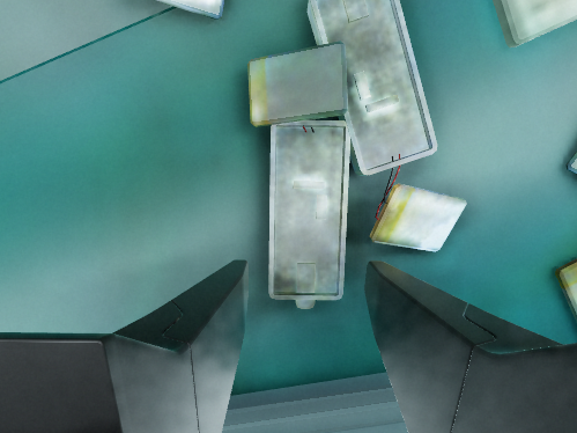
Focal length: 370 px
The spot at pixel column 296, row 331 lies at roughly 0.137 metres from the camera.
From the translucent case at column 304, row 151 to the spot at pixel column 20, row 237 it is 0.105 metres.
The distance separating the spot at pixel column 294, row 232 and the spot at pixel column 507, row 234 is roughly 0.078 metres.
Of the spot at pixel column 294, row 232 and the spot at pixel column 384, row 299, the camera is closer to the spot at pixel column 384, row 299.
